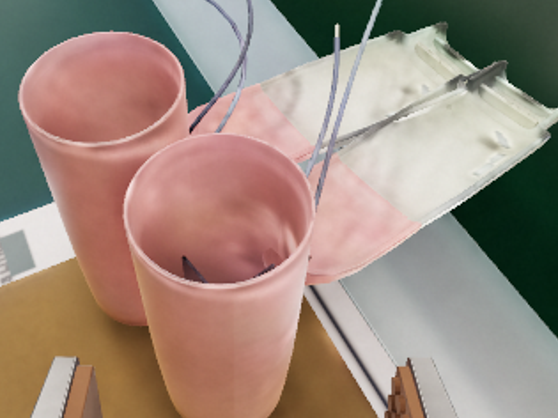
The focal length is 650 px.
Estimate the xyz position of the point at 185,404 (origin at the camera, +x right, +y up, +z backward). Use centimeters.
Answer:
(-2.6, -5.3, -17.9)

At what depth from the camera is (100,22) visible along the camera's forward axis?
0.30 metres

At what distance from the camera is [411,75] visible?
0.756 feet

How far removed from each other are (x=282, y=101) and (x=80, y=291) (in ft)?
0.31

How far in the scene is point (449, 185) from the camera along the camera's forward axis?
0.641 ft

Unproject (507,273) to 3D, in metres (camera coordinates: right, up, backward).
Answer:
(0.082, -0.023, -0.243)

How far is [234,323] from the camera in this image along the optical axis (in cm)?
13.1

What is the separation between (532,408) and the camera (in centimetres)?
20.8

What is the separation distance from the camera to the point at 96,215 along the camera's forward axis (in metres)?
0.16

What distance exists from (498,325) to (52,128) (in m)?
0.15

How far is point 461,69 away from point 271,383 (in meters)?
0.13

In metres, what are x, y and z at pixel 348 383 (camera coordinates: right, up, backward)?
(0.021, -0.054, -0.207)

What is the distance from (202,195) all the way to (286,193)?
0.02 metres

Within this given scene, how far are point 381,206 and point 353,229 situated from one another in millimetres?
13

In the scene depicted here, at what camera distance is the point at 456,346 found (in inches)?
8.58

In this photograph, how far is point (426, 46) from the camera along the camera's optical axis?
0.23m

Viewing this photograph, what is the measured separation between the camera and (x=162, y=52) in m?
0.16
